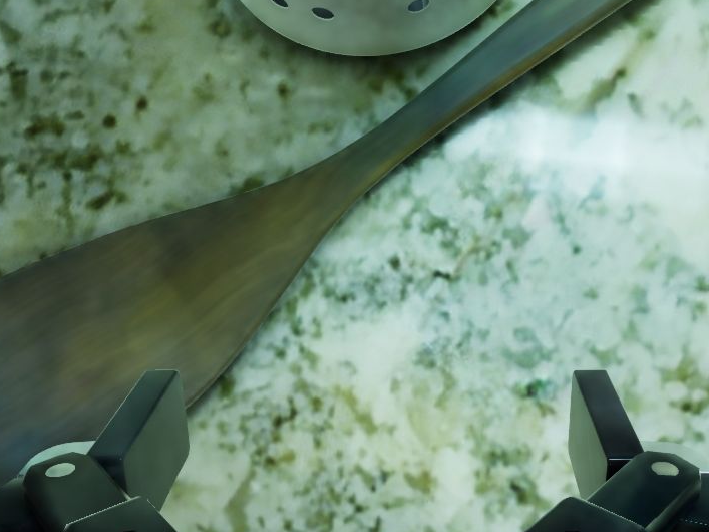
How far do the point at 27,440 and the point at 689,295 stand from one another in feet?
0.693

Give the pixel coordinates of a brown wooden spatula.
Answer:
(127, 285)

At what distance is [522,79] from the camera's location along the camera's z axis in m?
0.272

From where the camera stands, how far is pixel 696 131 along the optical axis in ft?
0.849

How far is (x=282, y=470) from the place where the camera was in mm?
251

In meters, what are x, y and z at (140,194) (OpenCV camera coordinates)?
(-0.074, -0.025, 0.282)

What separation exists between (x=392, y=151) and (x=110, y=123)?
0.104 m

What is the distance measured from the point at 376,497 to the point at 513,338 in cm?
6.7

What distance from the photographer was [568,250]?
10.04 inches

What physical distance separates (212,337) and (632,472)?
0.530ft

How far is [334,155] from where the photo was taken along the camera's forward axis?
10.49 inches

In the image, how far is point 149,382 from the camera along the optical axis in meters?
0.167

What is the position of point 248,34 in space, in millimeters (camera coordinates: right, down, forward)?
(-38, -83, 291)

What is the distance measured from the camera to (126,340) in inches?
10.12

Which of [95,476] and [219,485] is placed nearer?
[95,476]

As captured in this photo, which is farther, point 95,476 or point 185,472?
point 185,472

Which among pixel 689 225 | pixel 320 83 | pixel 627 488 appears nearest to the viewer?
pixel 627 488

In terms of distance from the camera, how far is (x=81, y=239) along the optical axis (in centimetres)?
28.1
